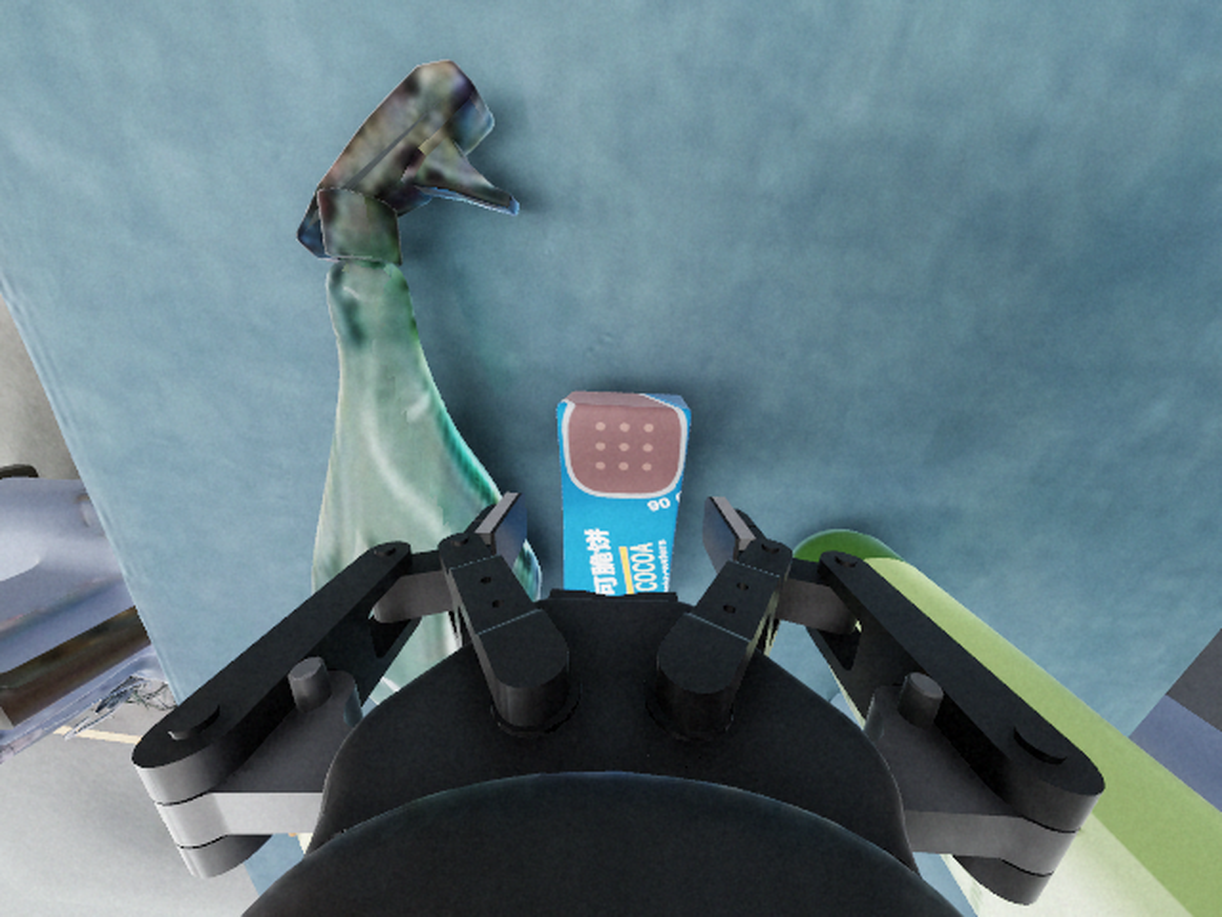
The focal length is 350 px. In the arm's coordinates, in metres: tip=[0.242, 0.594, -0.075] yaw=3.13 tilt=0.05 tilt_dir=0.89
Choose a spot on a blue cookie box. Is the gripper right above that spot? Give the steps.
Blue cookie box: at (615, 478)
Spot straight below the gripper: (615, 504)
Offset right in the picture ≈ 0.000 m
Offset up in the picture ≈ 0.013 m
Picture right, in the arm's axes = (cos(yaw), sin(yaw)) = (cos(3.13), sin(3.13)) = (-1.000, 0.012)
Picture up, in the arm's axes = (-sin(yaw), cos(yaw)) = (-0.012, -1.000)
Move = offset right × picture right + offset up × picture up = 0.000 × (-1.000, 0.012) + 0.013 × (-0.012, -1.000) = (0.000, -0.013) m
Goal = tip + move = (0.242, 0.594) + (0.000, -0.013) = (0.242, 0.581) m
Length of the move = √(0.000² + (-0.013)²) = 0.013 m
Lined up (within 0.02 m)? 0.013 < 0.02, so yes
